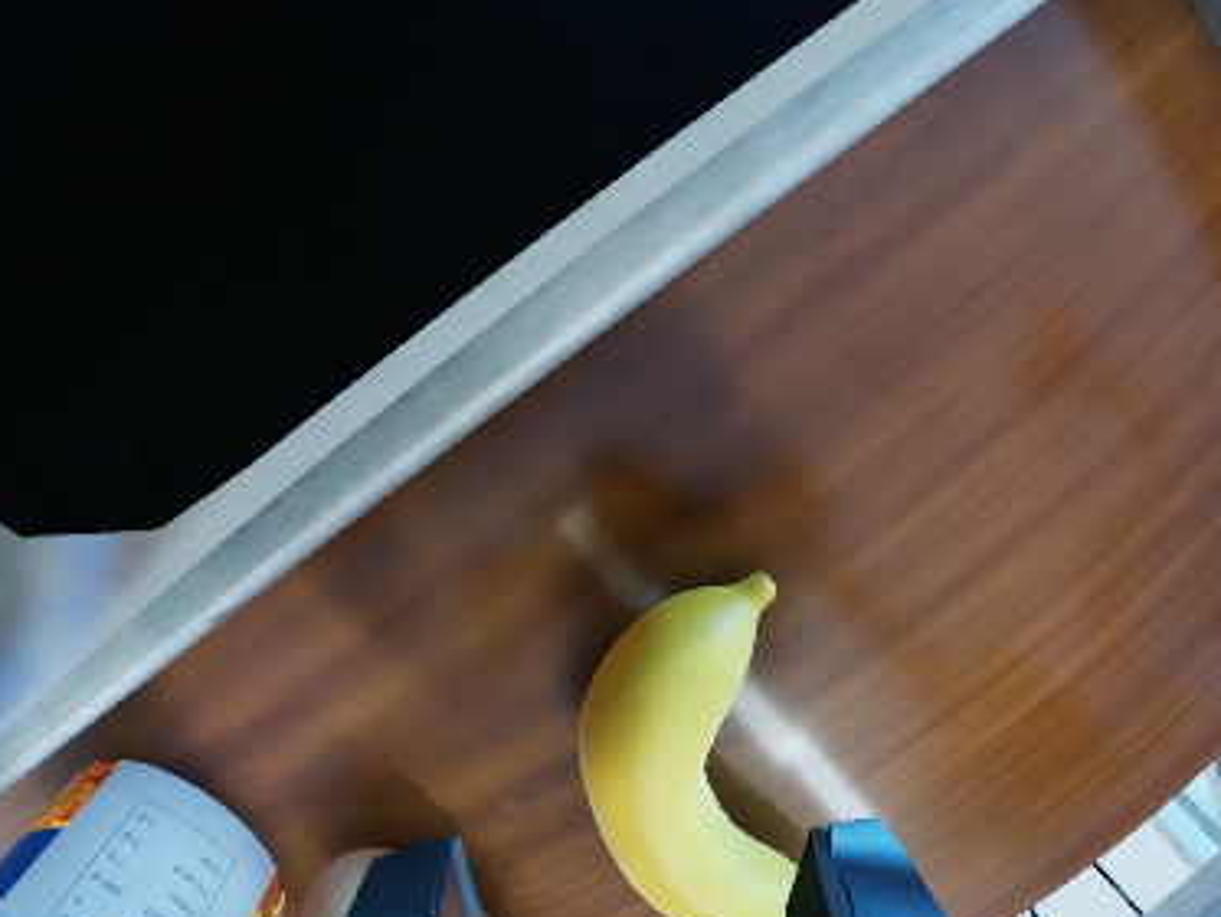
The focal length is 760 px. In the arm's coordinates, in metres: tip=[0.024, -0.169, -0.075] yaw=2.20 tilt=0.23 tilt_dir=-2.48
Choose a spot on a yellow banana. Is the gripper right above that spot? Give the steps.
Yellow banana: at (675, 820)
Spot straight below the gripper: (629, 825)
Offset right in the image ≈ 0.008 m
Offset up in the image ≈ 0.001 m
Image right, in the arm's axes = (cos(yaw), sin(yaw)) = (cos(2.20), sin(2.20)) = (-0.589, 0.808)
Image up, in the arm's axes = (-sin(yaw), cos(yaw)) = (-0.808, -0.589)
Move = offset right × image right + offset up × image up = 0.008 × (-0.589, 0.808) + 0.001 × (-0.808, -0.589) = (-0.006, 0.006) m
Goal = tip + move = (0.024, -0.169) + (-0.006, 0.006) = (0.018, -0.163) m
Distance to move = √((-0.006)² + 0.006²) = 0.008 m
Lined up (within 0.02 m)? 0.008 < 0.02, so yes
